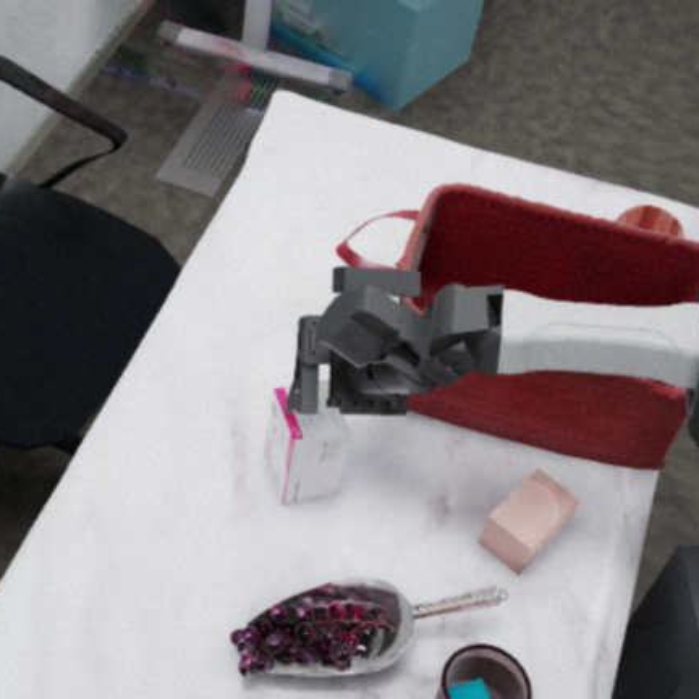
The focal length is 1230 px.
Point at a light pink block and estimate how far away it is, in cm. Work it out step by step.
Position in the image: (515, 534)
Opposite edges: (493, 555), (562, 486)
Span in the image = √((562 - 493)² + (555 - 486)²) = 98 px
True span ≈ 11.2 cm
Distance = focal length × true span / span in the image = 1230 × 11.2 / 98 = 140.6 cm
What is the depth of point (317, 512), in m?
1.417
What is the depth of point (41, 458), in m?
2.290
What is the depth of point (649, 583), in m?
2.261
